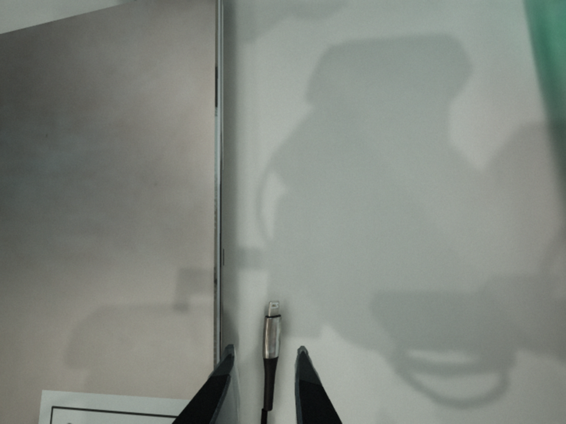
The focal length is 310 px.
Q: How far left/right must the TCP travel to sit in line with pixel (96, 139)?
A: Roughly 0.105 meters left for pixel (96, 139).
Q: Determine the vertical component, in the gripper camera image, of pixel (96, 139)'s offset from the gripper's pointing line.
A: Move 0.061 meters up.
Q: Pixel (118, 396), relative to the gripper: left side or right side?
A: Should be left.
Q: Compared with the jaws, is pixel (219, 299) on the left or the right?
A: Left, as far as I can tell.
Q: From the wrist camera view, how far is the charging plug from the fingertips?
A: I estimate 0.049 meters.
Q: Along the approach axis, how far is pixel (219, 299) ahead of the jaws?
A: 0.048 meters in the pointing direction.
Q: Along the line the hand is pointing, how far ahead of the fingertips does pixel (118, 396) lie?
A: Approximately 0.030 meters.
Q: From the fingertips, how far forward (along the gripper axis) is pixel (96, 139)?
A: Looks like 0.103 meters.
